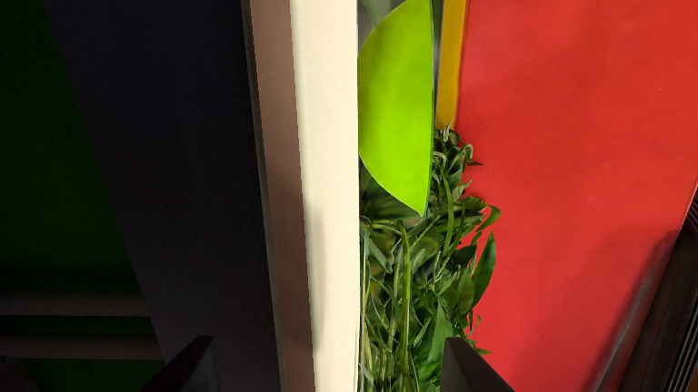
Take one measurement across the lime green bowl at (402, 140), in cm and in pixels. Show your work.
Real span ≈ 14.1 cm
Edges: (395, 8), (395, 197)
Span in the image = 197 − 8 = 189 px
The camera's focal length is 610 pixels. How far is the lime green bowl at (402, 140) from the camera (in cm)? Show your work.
Distance from the camera = focal length × real span / span in the image = 610 × 14.1 / 189 = 45.5 cm
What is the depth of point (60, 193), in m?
0.835
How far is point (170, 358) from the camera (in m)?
0.168
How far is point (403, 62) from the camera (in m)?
0.421
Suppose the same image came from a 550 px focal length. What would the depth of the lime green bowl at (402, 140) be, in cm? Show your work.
Distance from the camera = focal length × real span / span in the image = 550 × 14.1 / 189 = 41.0 cm
